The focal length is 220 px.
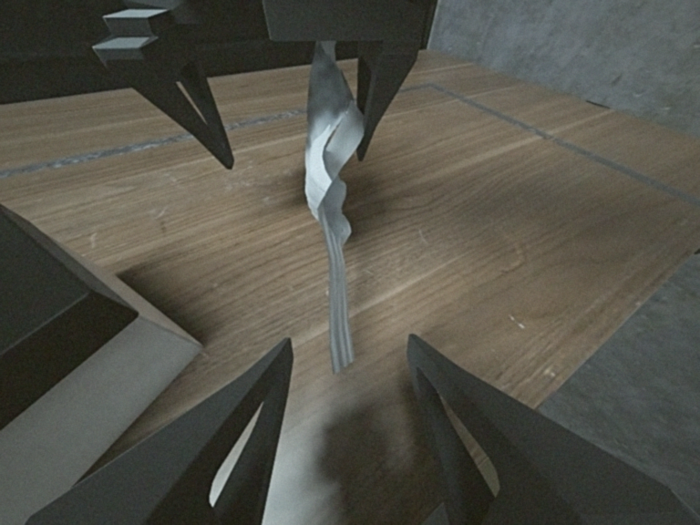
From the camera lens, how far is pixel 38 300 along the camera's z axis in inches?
3.09

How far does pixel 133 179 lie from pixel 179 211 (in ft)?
0.319

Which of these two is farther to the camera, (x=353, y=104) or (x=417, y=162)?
(x=417, y=162)

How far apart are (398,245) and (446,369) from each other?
0.146 m

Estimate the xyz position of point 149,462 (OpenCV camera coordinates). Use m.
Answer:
(-0.038, 0.038, 0.041)

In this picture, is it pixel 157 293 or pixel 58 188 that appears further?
pixel 58 188

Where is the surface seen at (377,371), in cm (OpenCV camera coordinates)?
(1.9, 7.3, 14.4)

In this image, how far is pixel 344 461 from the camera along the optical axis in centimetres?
11.8

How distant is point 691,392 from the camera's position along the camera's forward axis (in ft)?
1.570

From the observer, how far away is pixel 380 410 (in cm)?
13.1

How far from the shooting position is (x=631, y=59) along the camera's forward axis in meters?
0.385

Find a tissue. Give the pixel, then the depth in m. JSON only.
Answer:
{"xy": [320, 157], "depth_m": 0.112}

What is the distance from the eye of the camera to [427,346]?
0.089 metres

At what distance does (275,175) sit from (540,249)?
300 millimetres

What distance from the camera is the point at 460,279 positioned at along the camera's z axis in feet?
0.613

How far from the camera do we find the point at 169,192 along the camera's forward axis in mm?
246

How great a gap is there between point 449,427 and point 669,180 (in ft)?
1.506

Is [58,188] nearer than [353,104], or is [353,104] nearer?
[353,104]
